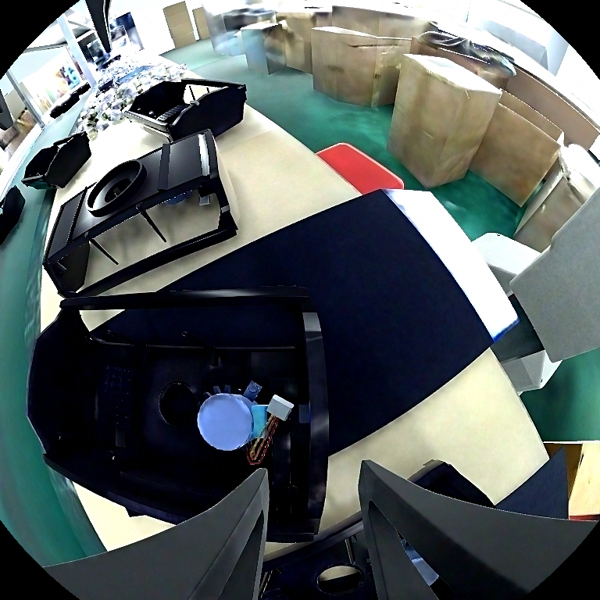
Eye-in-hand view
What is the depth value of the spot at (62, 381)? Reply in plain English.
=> Estimated at 120 millimeters.
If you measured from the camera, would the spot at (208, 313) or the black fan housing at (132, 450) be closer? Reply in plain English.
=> Going with the black fan housing at (132, 450).
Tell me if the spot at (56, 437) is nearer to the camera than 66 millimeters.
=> no
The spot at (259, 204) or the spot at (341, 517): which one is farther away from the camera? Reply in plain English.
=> The spot at (259, 204), by depth.
